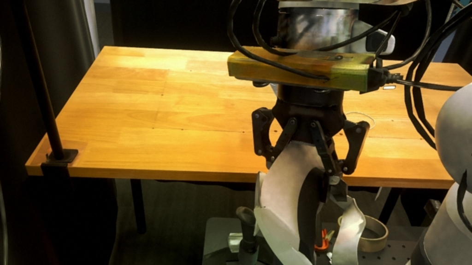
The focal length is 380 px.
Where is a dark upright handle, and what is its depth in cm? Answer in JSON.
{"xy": [245, 213], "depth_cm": 57.5}
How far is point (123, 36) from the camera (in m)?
1.50
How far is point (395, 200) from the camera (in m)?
1.58
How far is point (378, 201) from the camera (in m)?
1.94
